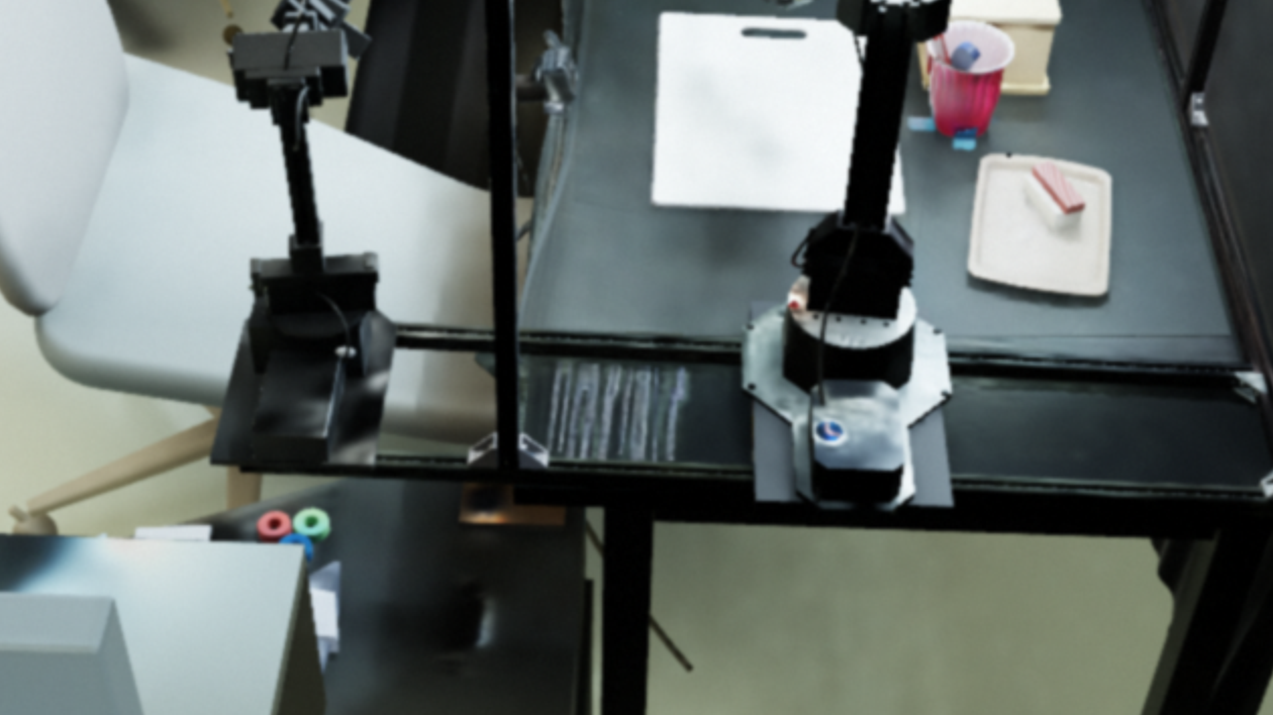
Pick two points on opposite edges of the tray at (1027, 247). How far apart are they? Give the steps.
Real size ≈ 15.2 cm
Edges: (972, 216), (1111, 231)
Apparent size = √((1111 - 972)² + (231 - 216)²) = 140 px
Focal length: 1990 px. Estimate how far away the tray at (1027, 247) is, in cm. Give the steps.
Distance = focal length × real size / apparent size = 1990 × 15.2 / 140 = 216.1 cm
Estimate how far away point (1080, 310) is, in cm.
209.9
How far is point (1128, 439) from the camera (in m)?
1.966
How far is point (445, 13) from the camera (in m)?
2.879
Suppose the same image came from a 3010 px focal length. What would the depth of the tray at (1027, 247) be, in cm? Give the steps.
Distance = focal length × real size / apparent size = 3010 × 15.2 / 140 = 326.8 cm
